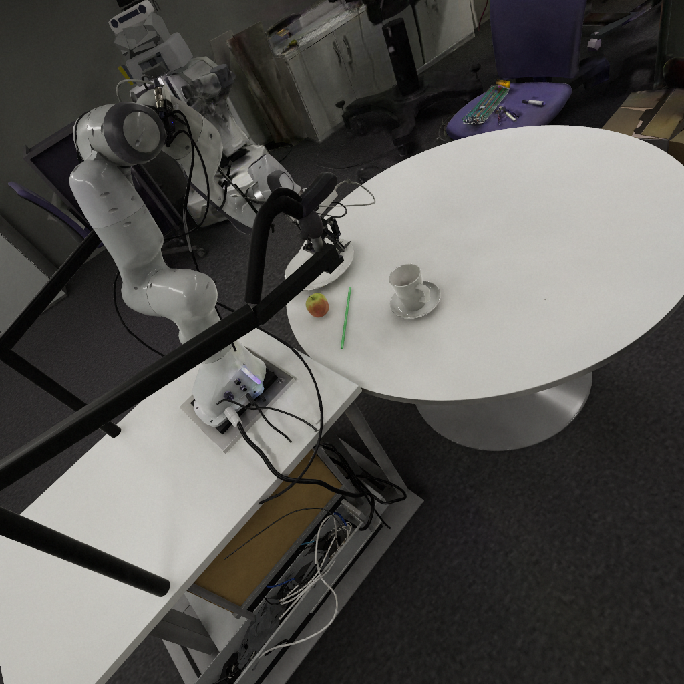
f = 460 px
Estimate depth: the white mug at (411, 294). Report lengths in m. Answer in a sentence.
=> The white mug at (411, 294) lies at roughly 1.20 metres from the camera.
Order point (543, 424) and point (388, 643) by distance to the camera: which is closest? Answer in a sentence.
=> Between point (543, 424) and point (388, 643), the one that comes first in depth is point (388, 643).
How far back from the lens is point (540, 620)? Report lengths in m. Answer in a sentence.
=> Along the camera's viewing axis, point (540, 620) is 1.32 metres out.
